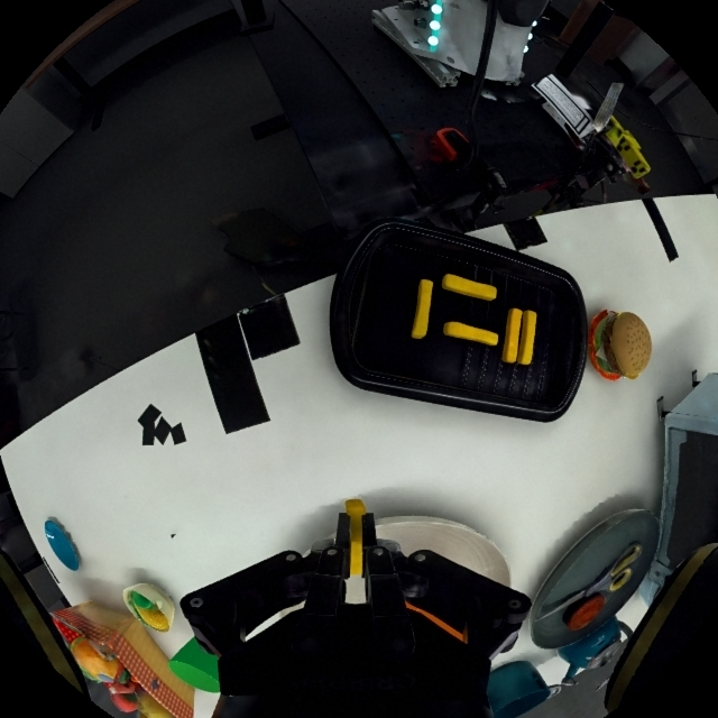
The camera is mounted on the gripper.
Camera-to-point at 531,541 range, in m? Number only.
0.265
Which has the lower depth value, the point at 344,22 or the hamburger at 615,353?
hamburger at 615,353
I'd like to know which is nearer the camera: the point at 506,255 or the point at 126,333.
point at 506,255
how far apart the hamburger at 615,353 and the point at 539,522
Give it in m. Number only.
0.205
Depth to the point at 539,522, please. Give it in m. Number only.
0.266
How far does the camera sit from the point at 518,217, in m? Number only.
1.053
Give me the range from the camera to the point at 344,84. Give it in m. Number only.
0.273
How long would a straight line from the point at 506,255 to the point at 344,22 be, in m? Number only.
0.477
